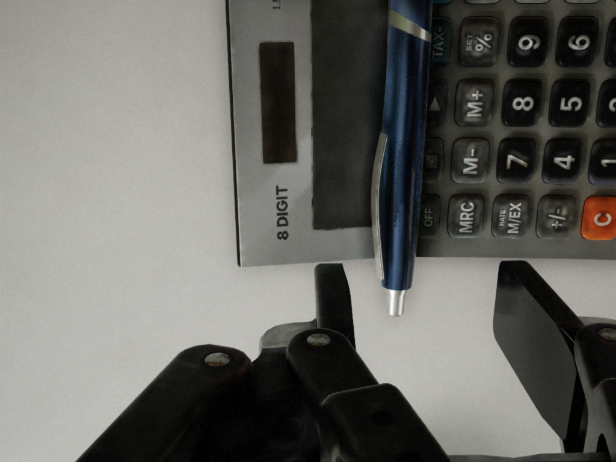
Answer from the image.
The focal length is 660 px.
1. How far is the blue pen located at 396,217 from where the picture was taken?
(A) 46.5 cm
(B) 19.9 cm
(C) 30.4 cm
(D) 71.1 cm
(B)
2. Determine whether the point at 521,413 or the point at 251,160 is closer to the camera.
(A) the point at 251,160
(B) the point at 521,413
(A)
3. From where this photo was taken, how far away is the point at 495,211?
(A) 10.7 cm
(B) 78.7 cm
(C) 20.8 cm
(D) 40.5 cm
(C)
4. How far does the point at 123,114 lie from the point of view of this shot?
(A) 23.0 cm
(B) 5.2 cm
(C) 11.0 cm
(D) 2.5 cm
(A)
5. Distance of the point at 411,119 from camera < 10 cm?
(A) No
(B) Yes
(A)
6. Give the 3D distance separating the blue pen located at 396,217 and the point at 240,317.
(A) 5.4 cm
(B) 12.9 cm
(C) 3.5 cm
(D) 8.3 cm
(D)
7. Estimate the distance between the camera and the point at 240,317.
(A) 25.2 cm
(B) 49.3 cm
(A)
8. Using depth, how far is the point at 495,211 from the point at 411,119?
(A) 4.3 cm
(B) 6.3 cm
(A)
